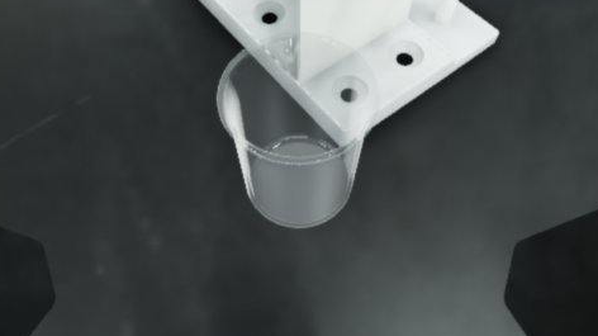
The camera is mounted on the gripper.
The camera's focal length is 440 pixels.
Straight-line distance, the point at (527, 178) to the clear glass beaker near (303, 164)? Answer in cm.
11.3
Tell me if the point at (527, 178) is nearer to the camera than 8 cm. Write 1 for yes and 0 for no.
0
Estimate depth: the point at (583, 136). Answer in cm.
19.2
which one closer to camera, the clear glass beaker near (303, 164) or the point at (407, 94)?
clear glass beaker near (303, 164)
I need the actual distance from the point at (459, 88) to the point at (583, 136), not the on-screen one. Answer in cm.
5.6
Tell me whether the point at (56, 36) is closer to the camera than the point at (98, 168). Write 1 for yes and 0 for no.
0
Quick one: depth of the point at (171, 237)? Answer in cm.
17.1
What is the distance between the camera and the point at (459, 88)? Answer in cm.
20.5
